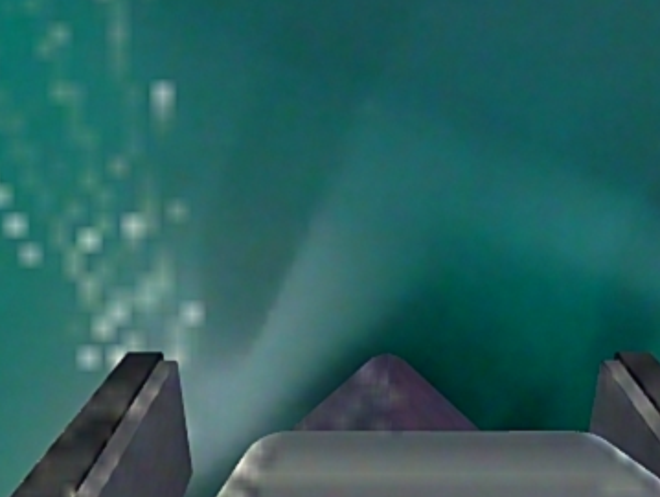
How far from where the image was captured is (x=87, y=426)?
0.283 ft

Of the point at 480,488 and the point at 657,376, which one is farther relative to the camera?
the point at 657,376

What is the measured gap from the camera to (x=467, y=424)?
12.7cm

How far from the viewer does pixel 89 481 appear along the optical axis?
0.077 metres

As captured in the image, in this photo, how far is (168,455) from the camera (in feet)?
0.328

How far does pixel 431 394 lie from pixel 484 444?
9.5 cm

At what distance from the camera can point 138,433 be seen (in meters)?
0.087

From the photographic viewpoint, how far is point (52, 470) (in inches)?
3.08

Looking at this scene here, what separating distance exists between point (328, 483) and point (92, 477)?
0.064 m

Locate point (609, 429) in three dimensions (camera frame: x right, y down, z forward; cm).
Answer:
(5.0, 3.3, 9.5)

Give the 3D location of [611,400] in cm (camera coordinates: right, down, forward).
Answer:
(5.0, 2.8, 9.4)

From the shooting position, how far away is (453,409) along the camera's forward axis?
126 mm

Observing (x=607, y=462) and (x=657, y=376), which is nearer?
(x=607, y=462)

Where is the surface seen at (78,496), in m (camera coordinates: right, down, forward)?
(-0.032, 0.033, 0.075)

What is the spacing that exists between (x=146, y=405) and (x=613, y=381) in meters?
0.079

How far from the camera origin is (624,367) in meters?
0.096

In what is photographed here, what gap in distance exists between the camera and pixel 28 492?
0.075 m
